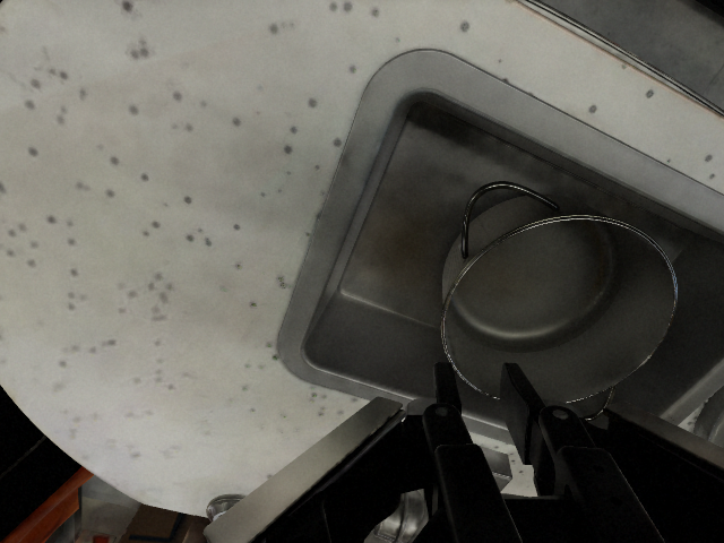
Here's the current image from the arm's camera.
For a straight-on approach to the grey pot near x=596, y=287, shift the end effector 4.1 inches to the right and 0.6 inches up.
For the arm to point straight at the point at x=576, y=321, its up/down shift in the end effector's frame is 0.5 inches down.
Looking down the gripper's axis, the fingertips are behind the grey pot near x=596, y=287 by 4.5 inches.
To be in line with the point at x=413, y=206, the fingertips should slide 1.0 inches to the left.
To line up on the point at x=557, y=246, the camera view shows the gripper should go up.
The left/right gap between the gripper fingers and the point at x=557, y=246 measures 2.8 inches to the right.
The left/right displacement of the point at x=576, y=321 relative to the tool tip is 3.7 inches to the right.
